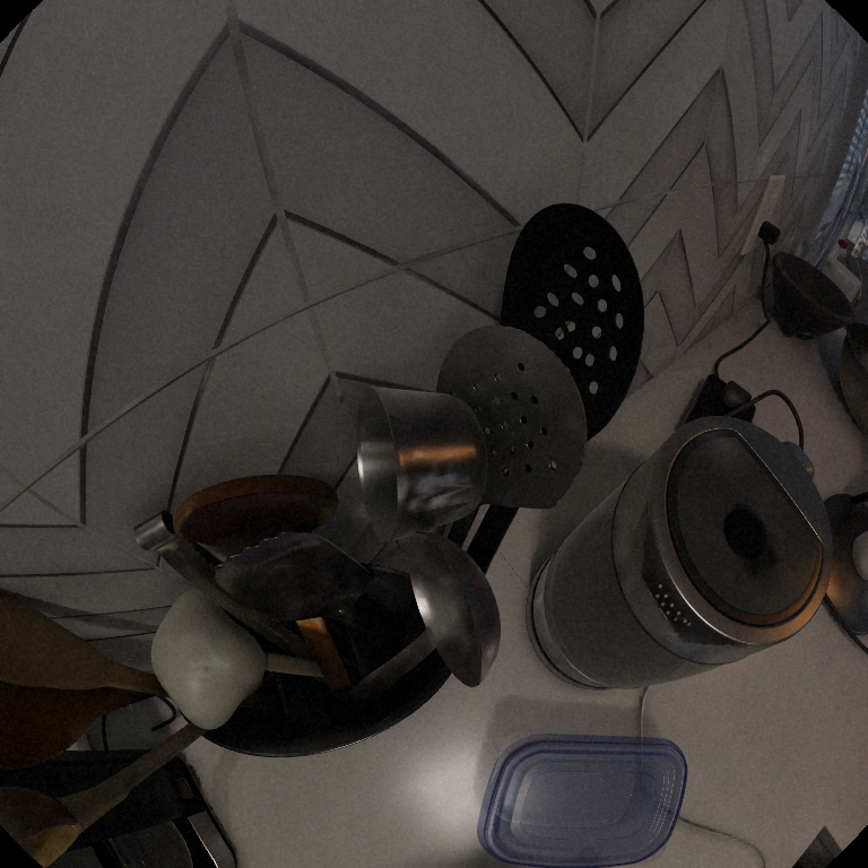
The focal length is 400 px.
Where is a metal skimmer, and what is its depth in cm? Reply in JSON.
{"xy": [567, 445], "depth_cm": 15.0}
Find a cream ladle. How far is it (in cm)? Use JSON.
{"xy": [202, 633], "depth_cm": 18.6}
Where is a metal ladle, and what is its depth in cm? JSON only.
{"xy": [456, 610], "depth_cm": 17.3}
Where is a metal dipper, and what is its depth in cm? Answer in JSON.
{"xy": [409, 484], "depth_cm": 13.8}
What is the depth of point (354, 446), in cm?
22.9
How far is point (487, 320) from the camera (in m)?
0.215
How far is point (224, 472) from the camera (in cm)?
18.0
